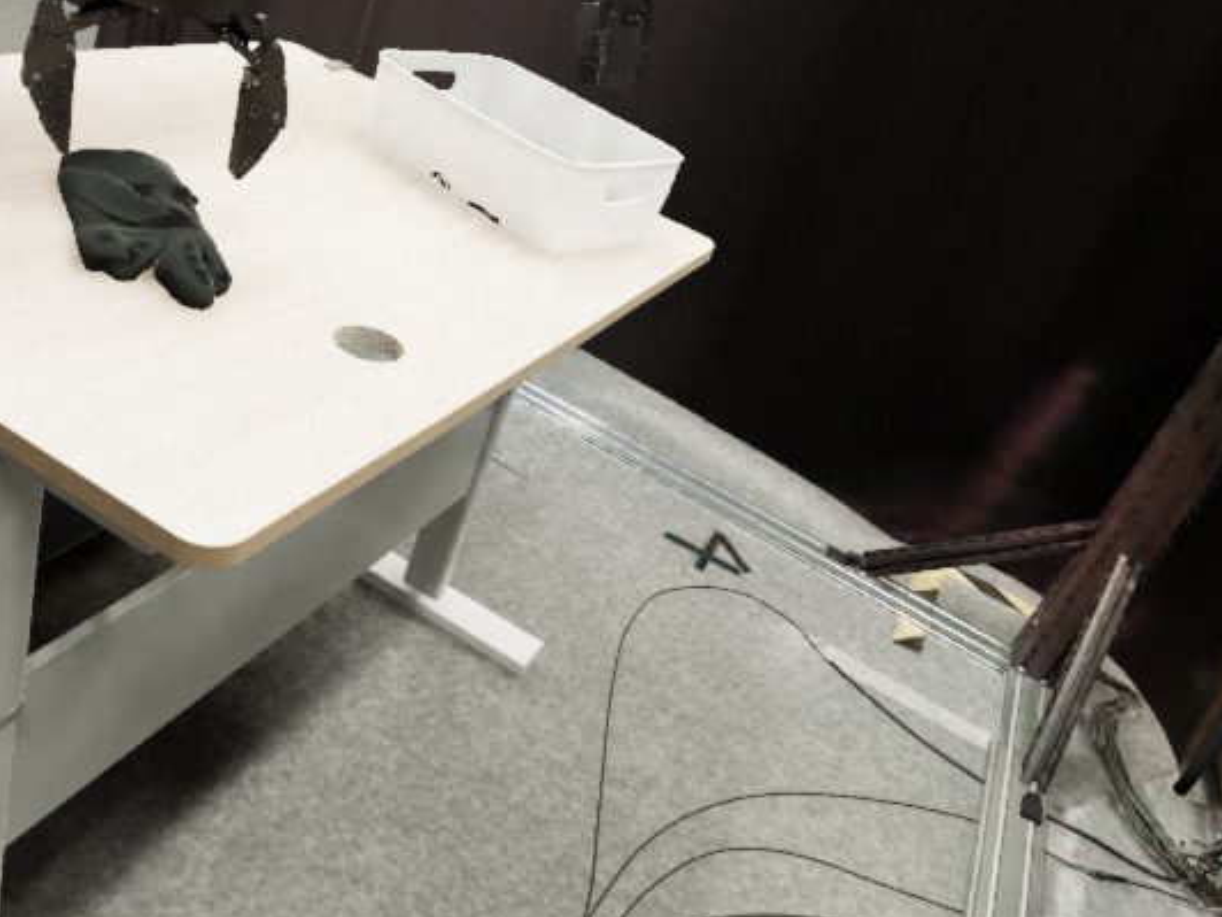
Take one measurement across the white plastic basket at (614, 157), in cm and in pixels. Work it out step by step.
Actual size: about 30.2 cm
Opposite edges: (374, 82), (654, 222)
Apparent size = sqrt((654 - 374)^2 + (222 - 82)^2) = 313 px
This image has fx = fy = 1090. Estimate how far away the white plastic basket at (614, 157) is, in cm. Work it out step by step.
Depth = focal length * actual size / apparent size = 1090 * 30.2 / 313 = 105.2 cm
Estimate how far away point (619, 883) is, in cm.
121.6
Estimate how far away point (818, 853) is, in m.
1.345
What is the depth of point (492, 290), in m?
0.890
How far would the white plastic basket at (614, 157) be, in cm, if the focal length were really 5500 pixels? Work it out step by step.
Depth = focal length * actual size / apparent size = 5500 * 30.2 / 313 = 530.7 cm
